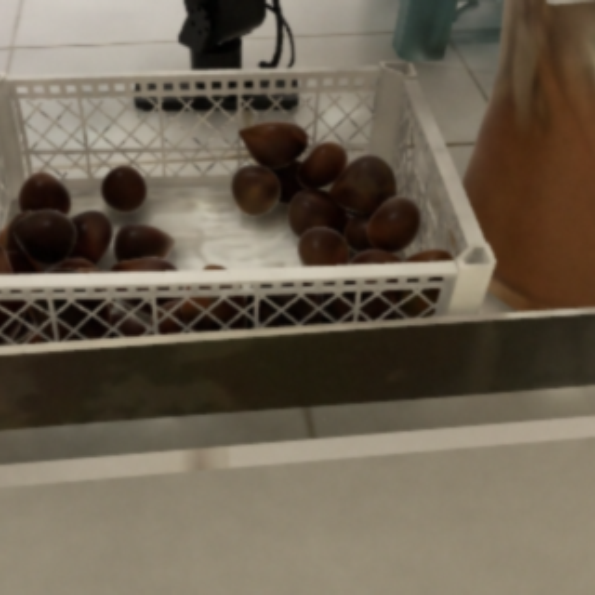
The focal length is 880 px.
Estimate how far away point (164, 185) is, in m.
0.92
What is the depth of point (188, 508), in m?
0.64
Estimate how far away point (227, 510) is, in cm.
63.4
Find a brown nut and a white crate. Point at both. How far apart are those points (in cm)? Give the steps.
Brown nut: pixel (39, 227), depth ≈ 75.6 cm
White crate: pixel (224, 225), depth ≈ 87.6 cm
Difference across the image ≈ 15.5 cm
Depth difference = 87.6 − 75.6 = 12.0 cm
Total distance = √(difference across the image² + depth difference²) = √(15.5² + 12.0²) = 19.6 cm
